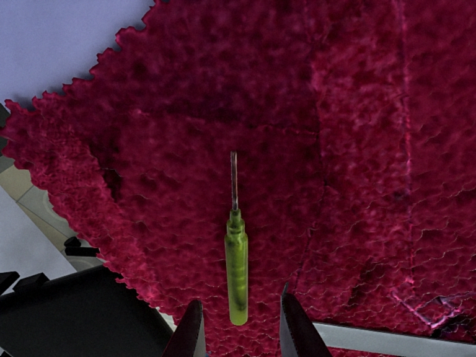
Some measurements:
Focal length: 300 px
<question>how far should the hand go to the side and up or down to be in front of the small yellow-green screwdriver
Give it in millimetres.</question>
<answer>Left 3 mm, up 3 mm</answer>
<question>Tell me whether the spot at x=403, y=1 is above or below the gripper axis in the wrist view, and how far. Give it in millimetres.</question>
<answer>Up 87 mm</answer>
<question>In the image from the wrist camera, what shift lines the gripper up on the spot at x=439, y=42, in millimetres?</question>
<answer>Right 57 mm, up 77 mm</answer>
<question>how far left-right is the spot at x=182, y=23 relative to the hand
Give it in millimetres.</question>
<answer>Left 17 mm</answer>
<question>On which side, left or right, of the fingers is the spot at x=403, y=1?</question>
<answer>Right</answer>
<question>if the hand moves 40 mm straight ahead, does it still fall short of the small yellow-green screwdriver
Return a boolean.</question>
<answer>False</answer>
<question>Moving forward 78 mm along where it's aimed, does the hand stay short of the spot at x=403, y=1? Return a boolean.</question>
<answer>False</answer>
